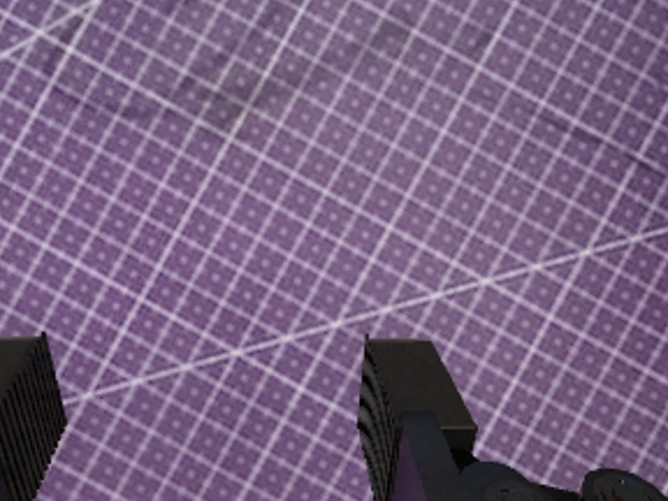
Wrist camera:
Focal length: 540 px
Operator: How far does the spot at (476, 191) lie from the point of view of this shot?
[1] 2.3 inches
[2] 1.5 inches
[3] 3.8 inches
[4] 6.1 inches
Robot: 4
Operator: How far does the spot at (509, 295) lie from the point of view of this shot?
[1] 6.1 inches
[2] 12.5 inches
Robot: 1
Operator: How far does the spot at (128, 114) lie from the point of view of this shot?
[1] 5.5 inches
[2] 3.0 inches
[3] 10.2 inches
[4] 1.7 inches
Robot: 1
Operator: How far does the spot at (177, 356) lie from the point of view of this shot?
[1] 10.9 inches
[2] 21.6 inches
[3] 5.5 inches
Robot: 3
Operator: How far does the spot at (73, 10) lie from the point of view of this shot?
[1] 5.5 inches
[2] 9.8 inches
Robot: 1
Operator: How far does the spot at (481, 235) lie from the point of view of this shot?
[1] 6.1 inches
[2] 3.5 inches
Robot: 1
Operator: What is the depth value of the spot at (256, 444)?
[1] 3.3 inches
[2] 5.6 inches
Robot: 2
